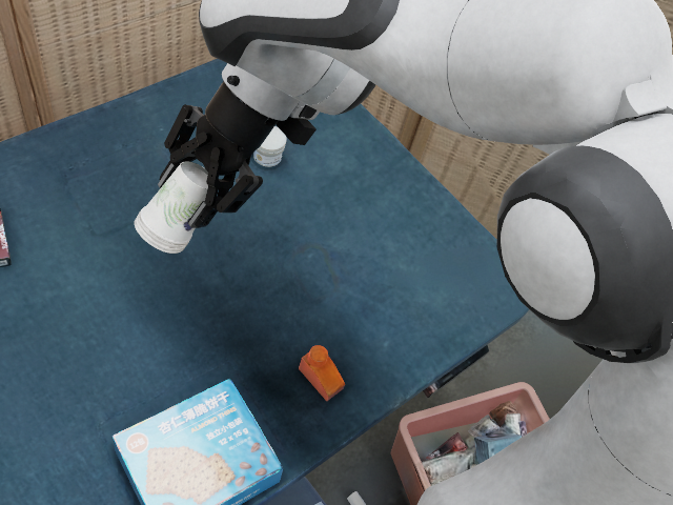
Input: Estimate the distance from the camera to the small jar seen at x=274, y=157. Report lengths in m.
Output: 1.212 meters
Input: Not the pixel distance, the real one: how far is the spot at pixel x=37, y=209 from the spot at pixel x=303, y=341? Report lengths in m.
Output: 0.448 meters
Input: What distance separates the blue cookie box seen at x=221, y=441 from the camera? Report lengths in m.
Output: 0.902 meters
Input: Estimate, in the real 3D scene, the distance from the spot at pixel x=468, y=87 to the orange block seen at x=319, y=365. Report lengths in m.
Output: 0.596 meters
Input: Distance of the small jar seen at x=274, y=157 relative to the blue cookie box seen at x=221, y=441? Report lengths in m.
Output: 0.500 meters
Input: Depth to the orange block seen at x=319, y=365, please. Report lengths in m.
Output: 0.995 meters
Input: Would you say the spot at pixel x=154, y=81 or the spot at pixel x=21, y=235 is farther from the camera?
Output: The spot at pixel x=154, y=81
